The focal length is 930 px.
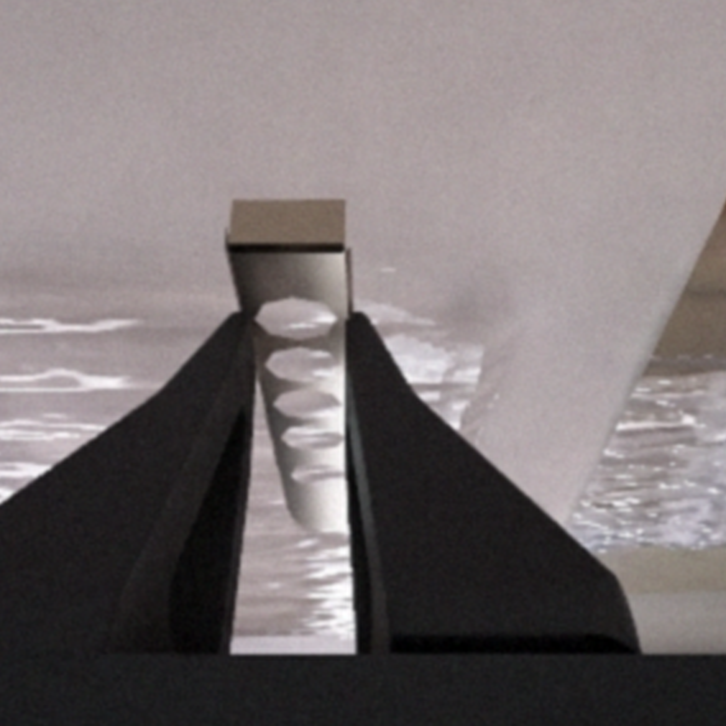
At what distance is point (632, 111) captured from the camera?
20.2cm

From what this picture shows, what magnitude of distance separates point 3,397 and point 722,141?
236mm

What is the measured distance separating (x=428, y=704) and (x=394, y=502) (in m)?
0.022

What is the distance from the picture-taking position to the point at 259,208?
0.126 m

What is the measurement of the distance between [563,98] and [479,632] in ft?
0.496

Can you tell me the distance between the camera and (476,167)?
218 millimetres

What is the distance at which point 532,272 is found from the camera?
25.9cm

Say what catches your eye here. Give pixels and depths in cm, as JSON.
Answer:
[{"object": "metal bracket", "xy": [290, 246], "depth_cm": 12.4}]

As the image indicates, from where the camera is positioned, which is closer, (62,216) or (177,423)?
(177,423)

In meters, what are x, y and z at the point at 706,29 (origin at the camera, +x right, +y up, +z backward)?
(0.069, 0.067, -0.181)

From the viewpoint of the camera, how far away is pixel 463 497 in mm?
89

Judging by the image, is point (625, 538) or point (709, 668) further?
point (625, 538)

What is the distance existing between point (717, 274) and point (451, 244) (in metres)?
0.693

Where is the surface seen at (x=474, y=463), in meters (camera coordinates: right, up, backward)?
(0.011, -0.010, -0.096)

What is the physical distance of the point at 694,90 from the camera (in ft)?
0.644

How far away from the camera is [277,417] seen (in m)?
0.172

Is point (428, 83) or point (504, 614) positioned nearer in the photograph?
point (504, 614)

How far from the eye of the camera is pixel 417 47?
0.184 meters
